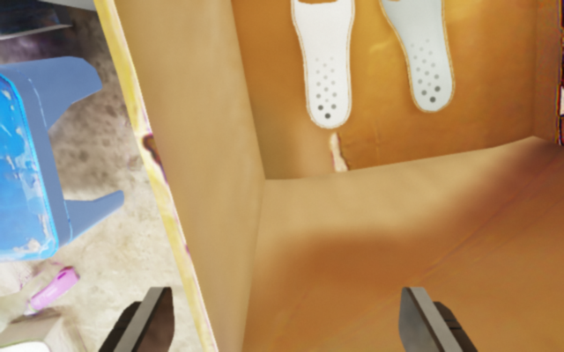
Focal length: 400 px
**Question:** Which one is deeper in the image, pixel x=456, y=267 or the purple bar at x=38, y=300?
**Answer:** the purple bar at x=38, y=300

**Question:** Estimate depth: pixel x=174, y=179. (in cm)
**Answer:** 19.7 cm

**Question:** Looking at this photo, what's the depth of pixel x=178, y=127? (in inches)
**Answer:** 8.7 in

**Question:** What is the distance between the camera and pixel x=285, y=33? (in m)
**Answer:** 0.569 m

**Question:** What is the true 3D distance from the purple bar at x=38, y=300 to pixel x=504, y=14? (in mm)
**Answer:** 954 mm

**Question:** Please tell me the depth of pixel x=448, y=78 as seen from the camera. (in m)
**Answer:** 0.537 m

